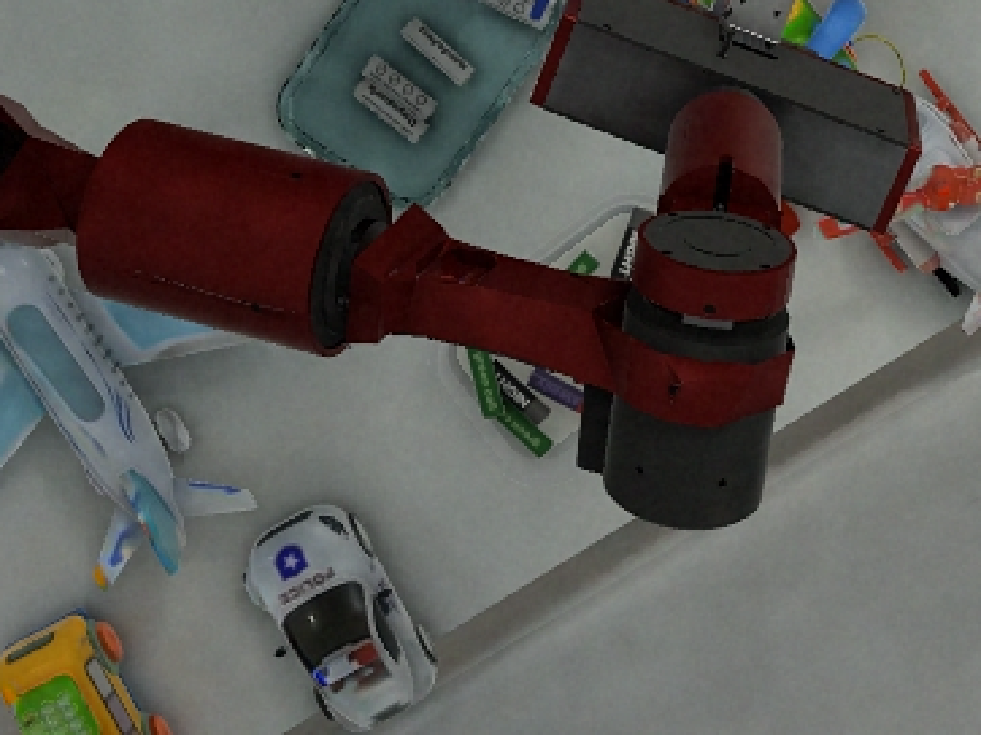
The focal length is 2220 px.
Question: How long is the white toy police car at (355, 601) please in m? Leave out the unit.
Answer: 0.14

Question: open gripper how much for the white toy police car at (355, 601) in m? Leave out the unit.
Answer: 0.08

